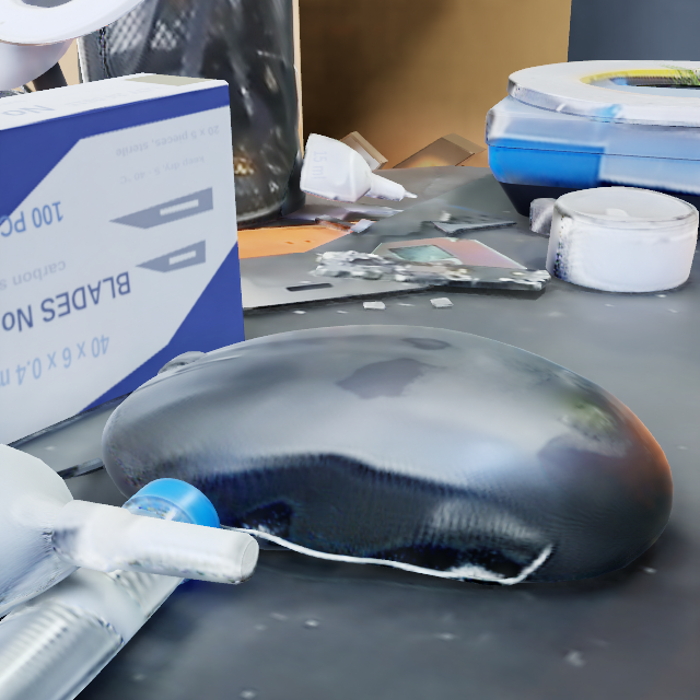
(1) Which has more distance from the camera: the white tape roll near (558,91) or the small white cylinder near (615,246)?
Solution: Of the two, the small white cylinder near (615,246) and the white tape roll near (558,91), the farther is the white tape roll.
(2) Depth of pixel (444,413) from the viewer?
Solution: By my estimate, pixel (444,413) is 22.7 centimetres from the camera.
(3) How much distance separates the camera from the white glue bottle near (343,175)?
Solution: From where the picture was taken, the white glue bottle near (343,175) is about 48.1 centimetres away.
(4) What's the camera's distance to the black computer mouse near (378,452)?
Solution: In camera coordinates, the black computer mouse near (378,452) has a depth of 22.5 centimetres.
